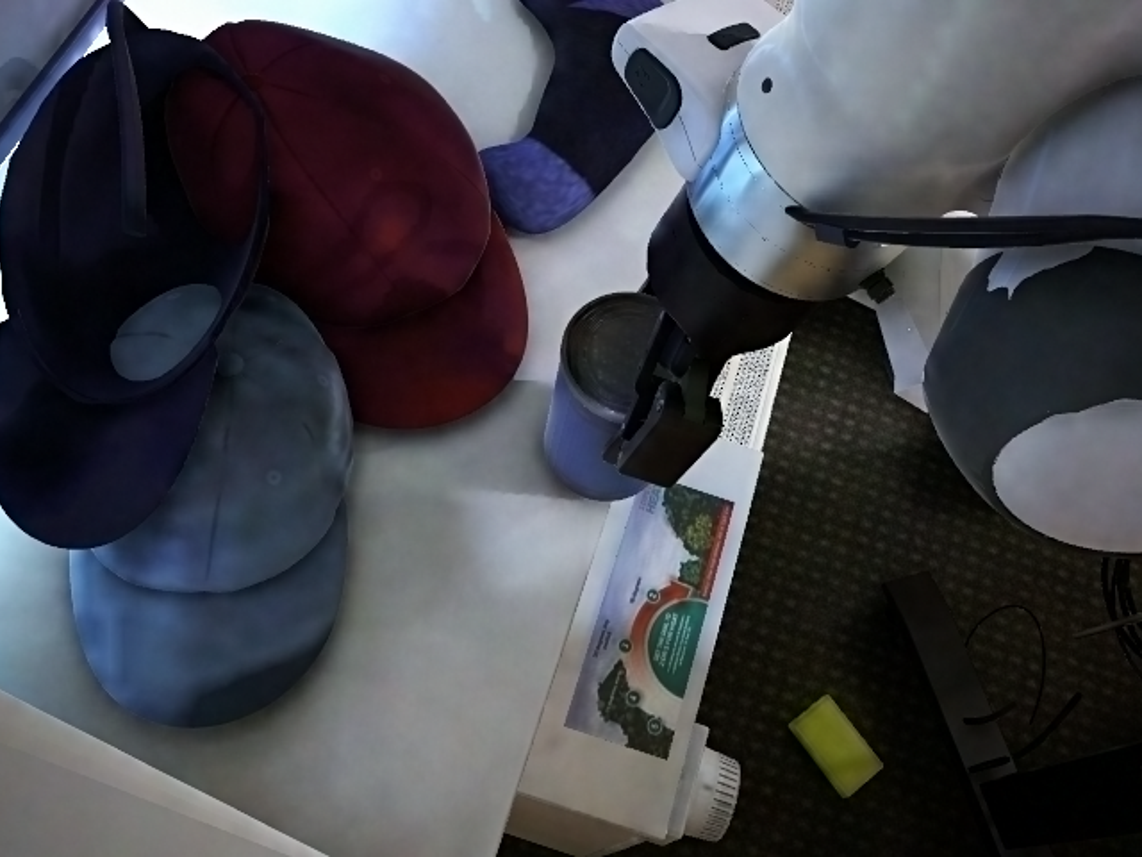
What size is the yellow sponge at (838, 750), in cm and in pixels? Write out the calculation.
True span ~ 11.4 cm
Edges: (806, 710), (864, 783)
Apparent span = sqrt((864 - 806)**2 + (783 - 710)**2) = 93 px
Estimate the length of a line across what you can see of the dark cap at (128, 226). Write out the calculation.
True span ~ 28.0 cm
Edges: (19, 528), (197, 37)
Apparent span = sqrt((197 - 19)**2 + (528 - 37)**2) = 522 px
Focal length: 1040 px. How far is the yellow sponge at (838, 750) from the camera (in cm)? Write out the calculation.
Distance = focal length * true span / apparent span = 1040 * 11.4 / 93 = 127.5 cm
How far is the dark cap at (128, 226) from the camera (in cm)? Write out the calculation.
Distance = focal length * true span / apparent span = 1040 * 28.0 / 522 = 55.8 cm
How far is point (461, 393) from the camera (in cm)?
61.4
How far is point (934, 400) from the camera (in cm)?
29.4
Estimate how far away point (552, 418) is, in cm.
57.7
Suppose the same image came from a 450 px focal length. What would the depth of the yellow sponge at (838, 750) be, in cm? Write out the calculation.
Distance = focal length * true span / apparent span = 450 * 11.4 / 93 = 55.2 cm
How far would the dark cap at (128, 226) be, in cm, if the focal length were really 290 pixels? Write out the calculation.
Distance = focal length * true span / apparent span = 290 * 28.0 / 522 = 15.6 cm
